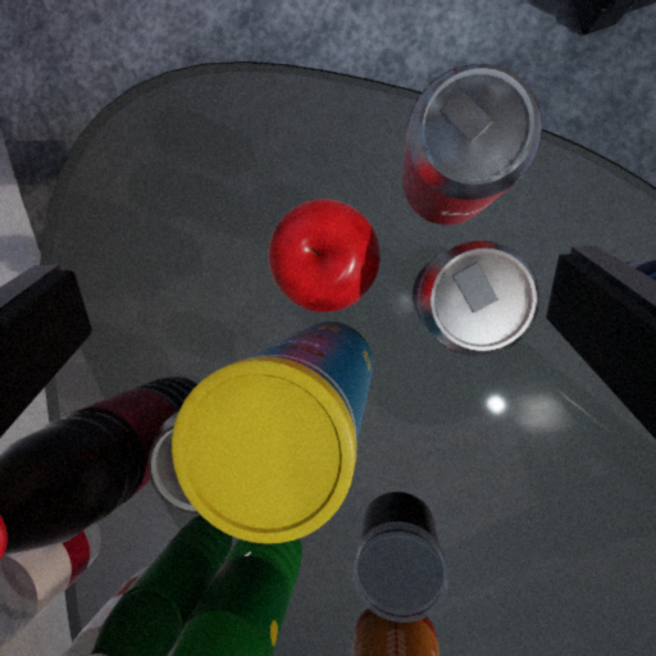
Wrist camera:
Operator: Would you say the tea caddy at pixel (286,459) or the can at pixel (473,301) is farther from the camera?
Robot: the can
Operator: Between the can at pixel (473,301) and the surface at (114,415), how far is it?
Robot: approx. 8 inches
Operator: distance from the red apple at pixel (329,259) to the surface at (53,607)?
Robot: approx. 38 inches
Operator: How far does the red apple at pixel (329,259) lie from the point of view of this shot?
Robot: approx. 12 inches
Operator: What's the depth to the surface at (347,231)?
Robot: approx. 11 inches
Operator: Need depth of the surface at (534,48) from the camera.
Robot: approx. 27 inches
